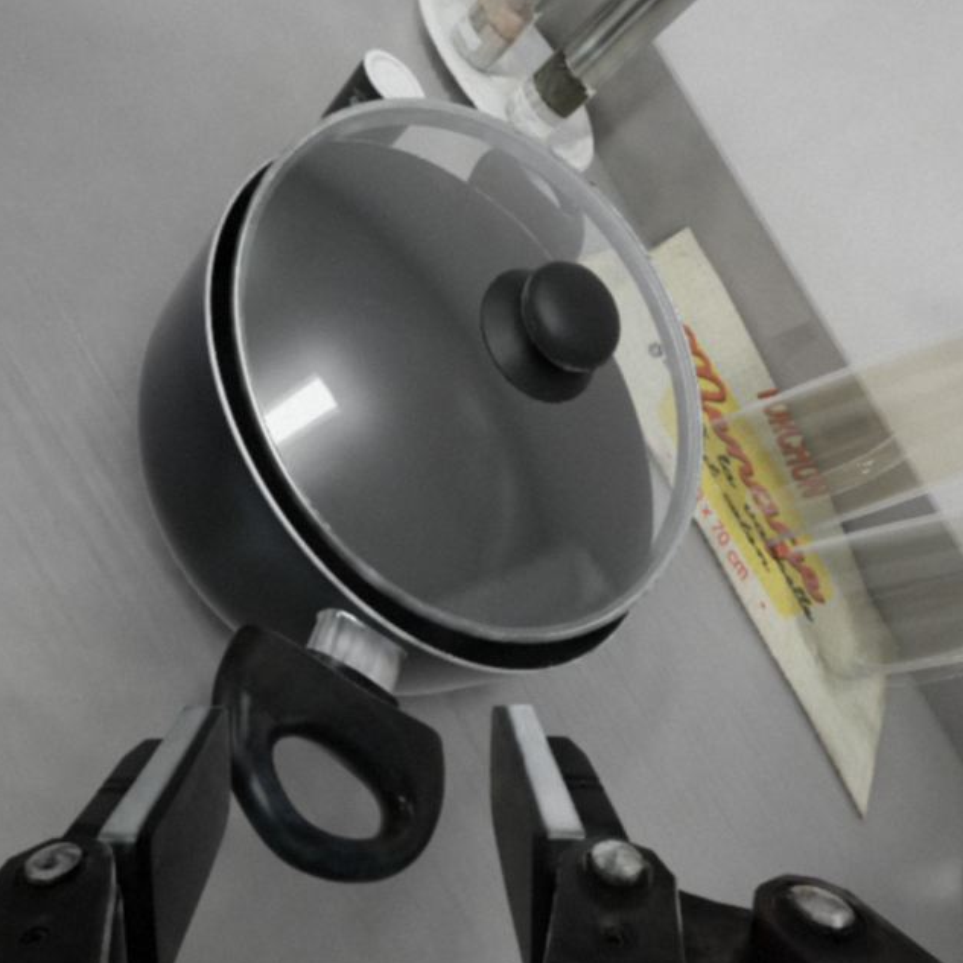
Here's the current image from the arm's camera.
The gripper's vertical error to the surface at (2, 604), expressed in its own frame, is 0.018 m down.
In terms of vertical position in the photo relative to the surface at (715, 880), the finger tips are further up.
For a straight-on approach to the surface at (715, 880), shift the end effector 0.202 m to the right and 0.249 m down.
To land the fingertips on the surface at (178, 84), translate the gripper 0.124 m to the left, 0.233 m up and 0.314 m forward.
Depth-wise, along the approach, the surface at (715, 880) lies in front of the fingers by 0.286 m.
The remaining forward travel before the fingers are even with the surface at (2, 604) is 0.129 m.
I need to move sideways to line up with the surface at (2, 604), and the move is 0.138 m to the left.
